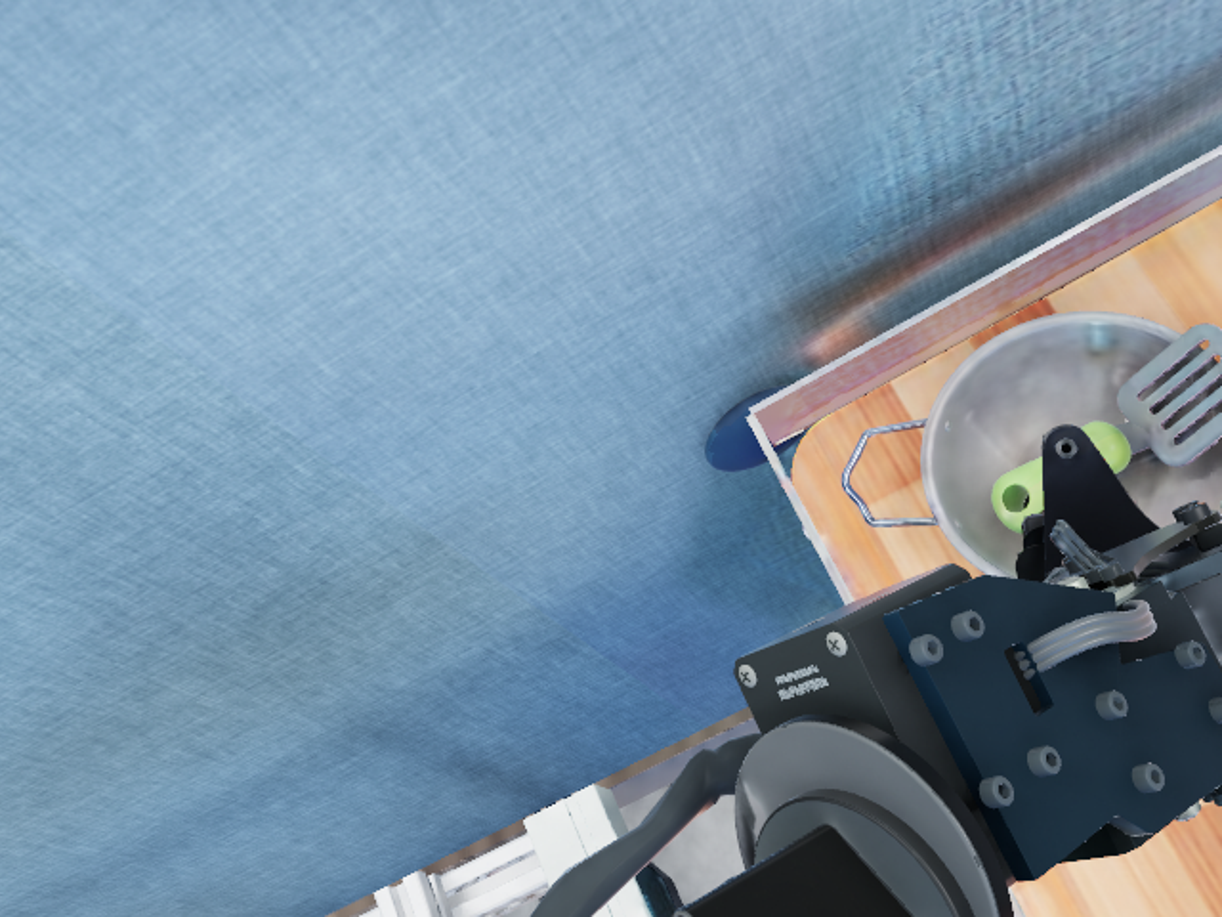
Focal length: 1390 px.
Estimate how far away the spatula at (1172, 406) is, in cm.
43.7
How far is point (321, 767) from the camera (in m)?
0.772
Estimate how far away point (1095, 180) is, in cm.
54.3
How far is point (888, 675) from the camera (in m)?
0.210
